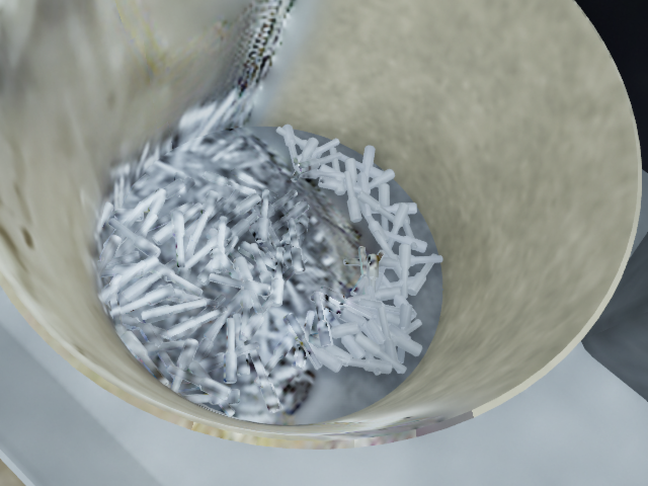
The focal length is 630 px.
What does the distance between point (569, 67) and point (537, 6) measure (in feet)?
0.089

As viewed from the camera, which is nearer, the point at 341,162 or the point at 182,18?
the point at 182,18

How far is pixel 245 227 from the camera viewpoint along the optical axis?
316 millimetres

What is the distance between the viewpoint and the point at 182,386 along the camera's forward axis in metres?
0.269

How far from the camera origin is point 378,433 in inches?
6.55

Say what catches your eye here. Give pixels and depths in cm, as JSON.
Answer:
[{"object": "silver pins", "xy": [308, 252], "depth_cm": 32.5}]

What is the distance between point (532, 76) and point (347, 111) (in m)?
0.116

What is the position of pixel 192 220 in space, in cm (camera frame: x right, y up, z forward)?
(-6.7, 1.2, 31.8)

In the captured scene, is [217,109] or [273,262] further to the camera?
[217,109]

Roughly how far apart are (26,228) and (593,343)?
0.292m

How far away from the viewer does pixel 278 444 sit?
6.31 inches

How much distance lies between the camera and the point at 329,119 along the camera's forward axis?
1.171 ft

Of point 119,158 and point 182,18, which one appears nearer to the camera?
point 182,18

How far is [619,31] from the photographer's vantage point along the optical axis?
0.836 ft

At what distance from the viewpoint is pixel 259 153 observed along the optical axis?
1.147 ft

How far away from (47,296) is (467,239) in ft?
0.663

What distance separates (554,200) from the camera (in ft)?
0.817

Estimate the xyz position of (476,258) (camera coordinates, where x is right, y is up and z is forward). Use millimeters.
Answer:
(74, -8, 306)
